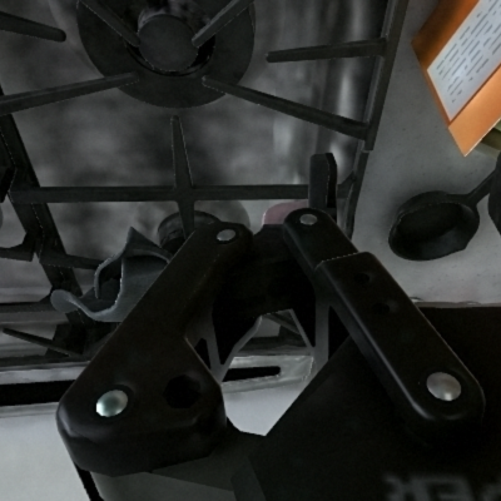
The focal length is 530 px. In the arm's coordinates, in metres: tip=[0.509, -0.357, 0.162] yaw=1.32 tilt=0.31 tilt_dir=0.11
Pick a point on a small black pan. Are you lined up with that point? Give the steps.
Small black pan: pixel (454, 223)
Going straight down, the gripper lands: above the picture
Gap right in the picture ≈ 0.144 m
Gap up in the picture ≈ -0.300 m
Picture right, in the arm's axes = (cos(yaw), sin(yaw)) = (cos(1.32), sin(1.32)) = (0.248, 0.969)
Picture up, in the arm's axes = (-sin(yaw), cos(yaw)) = (-0.969, 0.248)
Move = gap right * picture right + gap up * picture up = 0.144 * (0.248, 0.969) + (-0.300) * (-0.969, 0.248) = (0.326, 0.065) m
Goal = tip + move = (0.509, -0.357) + (0.326, 0.065) = (0.835, -0.292) m
Length of the move = sqrt(0.326^2 + 0.065^2) = 0.332 m
Lined up (within 0.02 m)? 0.332 >= 0.02, so no
